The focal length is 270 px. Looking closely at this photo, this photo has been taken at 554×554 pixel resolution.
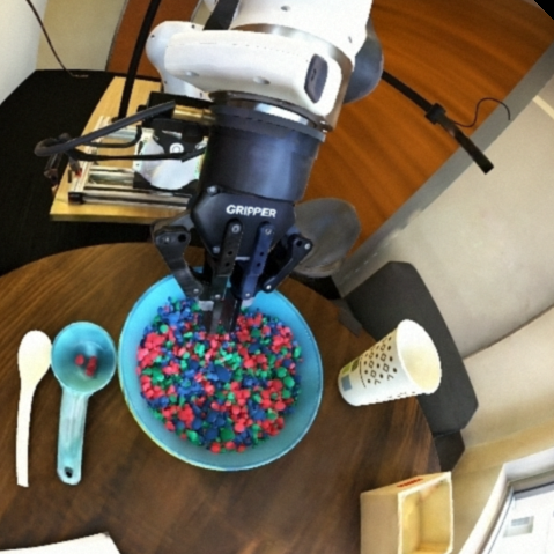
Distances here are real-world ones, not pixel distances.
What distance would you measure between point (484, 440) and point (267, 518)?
5.852 ft

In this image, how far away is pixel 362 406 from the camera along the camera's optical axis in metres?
0.33

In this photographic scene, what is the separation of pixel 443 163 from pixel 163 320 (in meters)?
1.82

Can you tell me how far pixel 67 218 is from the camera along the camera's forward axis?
498 mm

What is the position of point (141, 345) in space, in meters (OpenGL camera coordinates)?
(-0.110, -0.055, -0.198)

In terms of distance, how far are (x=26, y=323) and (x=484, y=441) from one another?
205.9 cm

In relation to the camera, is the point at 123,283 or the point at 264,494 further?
the point at 123,283

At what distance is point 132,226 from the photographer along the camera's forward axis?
1541 millimetres

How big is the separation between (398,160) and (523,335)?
1.38 meters

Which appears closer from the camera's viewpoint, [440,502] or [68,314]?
[68,314]

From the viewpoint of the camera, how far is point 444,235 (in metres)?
1.45

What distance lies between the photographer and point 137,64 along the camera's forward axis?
60.7cm

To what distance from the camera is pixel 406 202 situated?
5.420 ft

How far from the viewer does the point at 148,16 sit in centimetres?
48.2

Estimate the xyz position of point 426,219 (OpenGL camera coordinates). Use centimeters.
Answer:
(95.6, 37.4, -154.8)

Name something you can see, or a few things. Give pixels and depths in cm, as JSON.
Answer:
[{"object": "blue measuring spoon", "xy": [90, 337], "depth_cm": 20.6}, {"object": "white spoon", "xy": [39, 363], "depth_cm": 17.2}, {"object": "white napkin", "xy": [101, 548], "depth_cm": 10.7}, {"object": "white cup", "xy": [399, 360], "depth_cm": 24.5}, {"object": "cream wooden box", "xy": [412, 525], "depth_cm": 24.0}]

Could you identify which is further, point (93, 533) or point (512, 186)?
point (512, 186)

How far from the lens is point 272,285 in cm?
22.7
